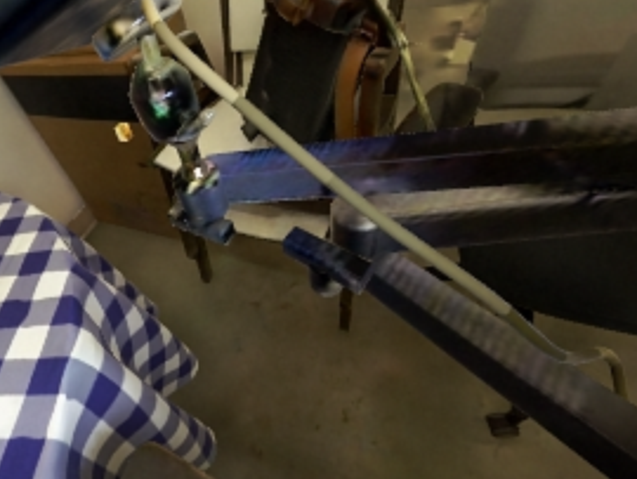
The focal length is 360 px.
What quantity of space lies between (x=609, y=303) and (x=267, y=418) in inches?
29.82

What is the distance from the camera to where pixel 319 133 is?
705 millimetres

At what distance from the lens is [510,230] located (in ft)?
0.733

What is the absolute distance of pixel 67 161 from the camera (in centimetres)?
114.0

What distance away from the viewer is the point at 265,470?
95.2 cm

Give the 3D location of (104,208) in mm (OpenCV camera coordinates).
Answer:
(-938, -130, 1334)

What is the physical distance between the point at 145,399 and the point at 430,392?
0.814 m

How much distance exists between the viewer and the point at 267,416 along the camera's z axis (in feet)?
3.364

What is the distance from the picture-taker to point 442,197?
212mm

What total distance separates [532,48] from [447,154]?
89.4cm

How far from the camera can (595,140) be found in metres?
0.193

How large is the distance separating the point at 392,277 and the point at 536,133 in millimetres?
93

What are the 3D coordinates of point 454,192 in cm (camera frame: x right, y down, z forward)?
(5.8, -2.6, 21.3)

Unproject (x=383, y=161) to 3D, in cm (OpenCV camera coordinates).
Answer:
(2.3, -3.8, 18.9)

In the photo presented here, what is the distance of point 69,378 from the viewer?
1.117ft

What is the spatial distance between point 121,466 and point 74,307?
0.255m

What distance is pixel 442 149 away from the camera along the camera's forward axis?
7.57 inches

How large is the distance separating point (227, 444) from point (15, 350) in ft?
2.467
